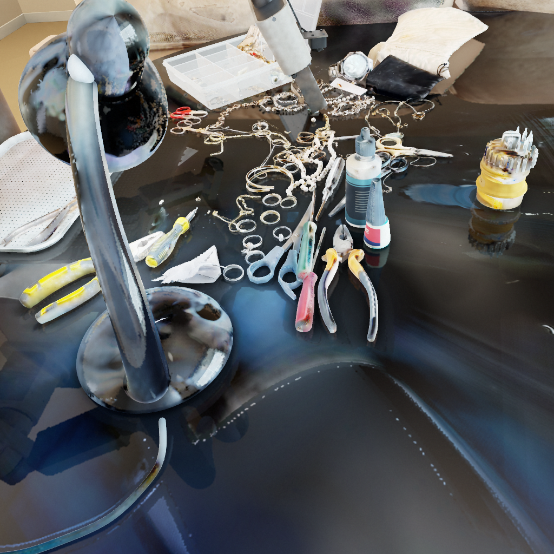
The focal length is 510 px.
1. What is the distance between the camera and the spot at column 62, row 62?
Roughly 405 mm
2. What is the distance between the camera and the black desk lamp at column 98, row 94?
Roughly 398 mm
3. What is the distance between the camera and the white card at column 346, row 87?
Roughly 873 mm
4. What is the distance between the camera and the spot at column 447, row 77?
Roughly 847 mm
